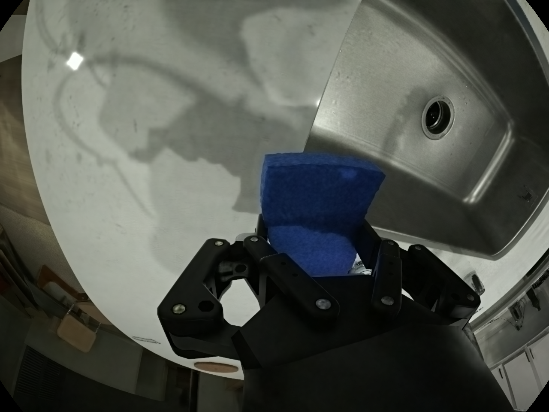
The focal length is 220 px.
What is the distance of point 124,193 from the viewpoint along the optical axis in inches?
8.53

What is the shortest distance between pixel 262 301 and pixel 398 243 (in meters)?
0.27

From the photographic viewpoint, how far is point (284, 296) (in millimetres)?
83

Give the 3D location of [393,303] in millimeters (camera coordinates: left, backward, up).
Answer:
(-43, -68, -35)

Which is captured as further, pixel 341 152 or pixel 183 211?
pixel 341 152

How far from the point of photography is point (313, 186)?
0.405ft

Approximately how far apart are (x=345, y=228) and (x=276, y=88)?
0.12m

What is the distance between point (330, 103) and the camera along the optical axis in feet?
1.29

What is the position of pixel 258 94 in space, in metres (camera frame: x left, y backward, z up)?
(0.013, -0.168, 0.091)

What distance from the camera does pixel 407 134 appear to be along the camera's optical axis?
1.458ft

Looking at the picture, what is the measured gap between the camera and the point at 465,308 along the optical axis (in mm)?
66

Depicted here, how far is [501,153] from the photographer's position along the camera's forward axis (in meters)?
0.45

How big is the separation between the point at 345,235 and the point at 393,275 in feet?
0.22

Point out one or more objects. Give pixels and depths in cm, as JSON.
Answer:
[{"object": "brown round board", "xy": [204, 366], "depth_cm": 69.3}]

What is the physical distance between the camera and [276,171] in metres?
0.12

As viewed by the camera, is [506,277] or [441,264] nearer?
[441,264]

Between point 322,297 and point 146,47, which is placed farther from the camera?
point 146,47

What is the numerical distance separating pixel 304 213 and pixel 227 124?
4.22 inches
